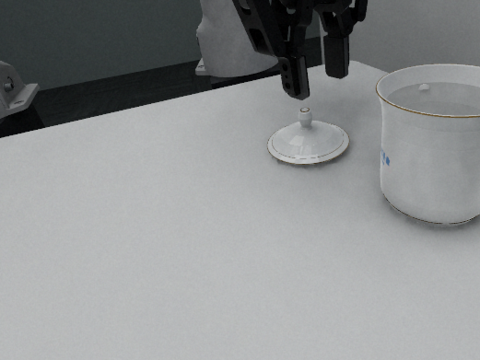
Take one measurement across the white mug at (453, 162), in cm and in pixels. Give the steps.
True span ≈ 12.3 cm
Edge pixels: (453, 63), (453, 226)
Span in the image = 226 - 63 = 163 px
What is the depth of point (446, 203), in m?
0.23
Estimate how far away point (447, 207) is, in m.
0.23
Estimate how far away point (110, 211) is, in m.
0.31
